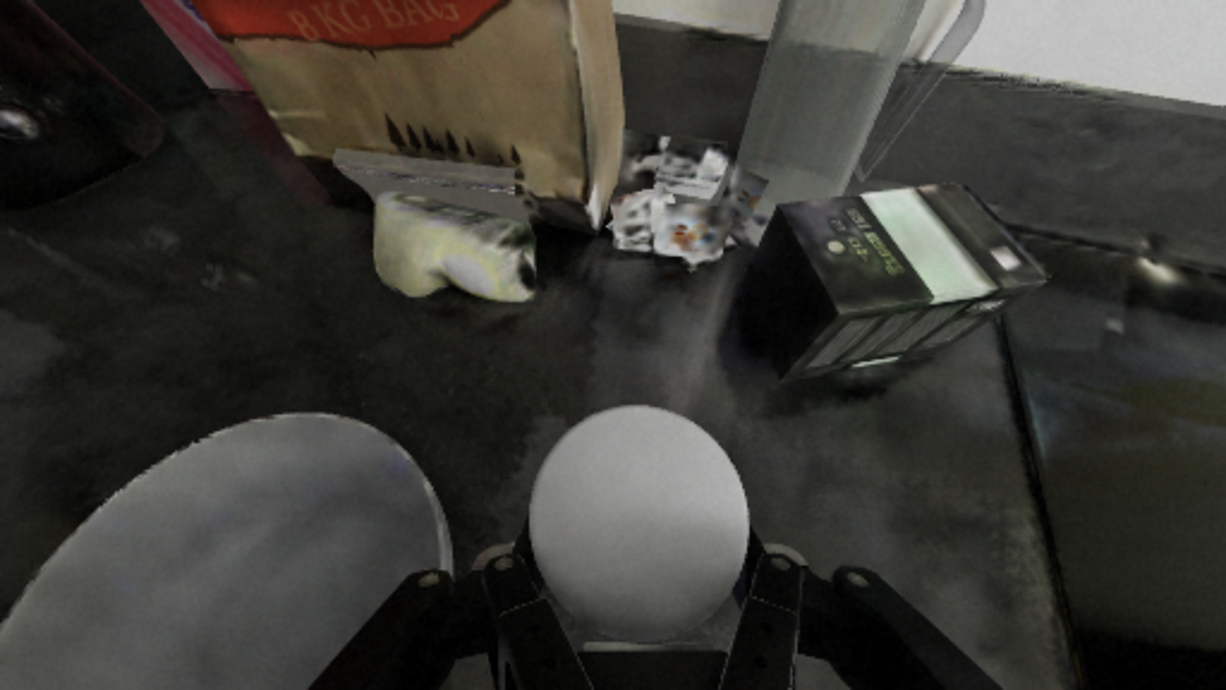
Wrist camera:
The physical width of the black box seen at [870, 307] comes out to 0.12 meters.
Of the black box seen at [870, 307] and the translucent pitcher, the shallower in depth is the black box.
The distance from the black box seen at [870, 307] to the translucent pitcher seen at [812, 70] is 0.17 meters.
